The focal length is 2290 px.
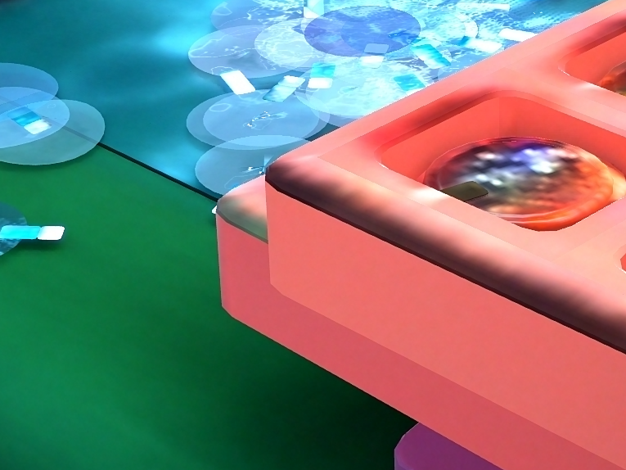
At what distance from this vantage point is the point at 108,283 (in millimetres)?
674

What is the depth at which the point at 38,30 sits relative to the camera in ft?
2.72

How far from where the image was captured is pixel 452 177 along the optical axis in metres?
0.55

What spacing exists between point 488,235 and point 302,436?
11.2 centimetres

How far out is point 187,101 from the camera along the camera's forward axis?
0.78 m

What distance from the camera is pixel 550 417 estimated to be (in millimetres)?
493

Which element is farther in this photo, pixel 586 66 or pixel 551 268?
pixel 586 66

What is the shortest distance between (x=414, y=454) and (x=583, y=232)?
7.0cm

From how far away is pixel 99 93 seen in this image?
782 millimetres

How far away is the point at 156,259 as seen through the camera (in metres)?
0.69

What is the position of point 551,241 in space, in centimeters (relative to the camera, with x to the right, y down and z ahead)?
(5.3, 0.2, 50.8)

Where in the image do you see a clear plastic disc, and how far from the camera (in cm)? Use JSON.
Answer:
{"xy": [82, 124], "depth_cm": 75.8}

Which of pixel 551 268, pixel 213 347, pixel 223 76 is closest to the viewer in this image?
pixel 551 268

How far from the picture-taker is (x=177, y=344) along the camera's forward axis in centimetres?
64.3

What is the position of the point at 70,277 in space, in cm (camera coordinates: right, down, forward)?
(-7.2, 1.2, 67.8)

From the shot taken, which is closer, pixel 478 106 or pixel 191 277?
pixel 478 106

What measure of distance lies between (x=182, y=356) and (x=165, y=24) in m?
0.22

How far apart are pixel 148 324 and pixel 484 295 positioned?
0.18 m
